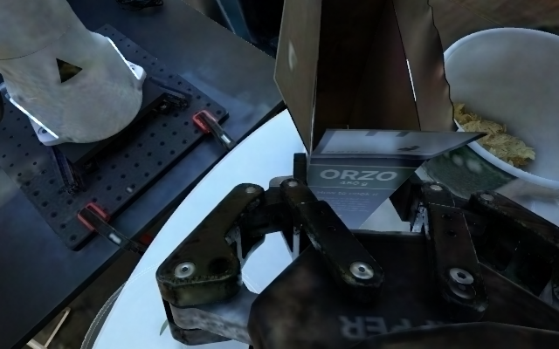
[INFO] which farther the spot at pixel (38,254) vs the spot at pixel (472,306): The spot at pixel (38,254)
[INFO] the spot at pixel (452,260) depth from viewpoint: 77 mm
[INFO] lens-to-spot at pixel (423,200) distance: 113 mm
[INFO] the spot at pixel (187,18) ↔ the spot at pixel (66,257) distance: 505 mm
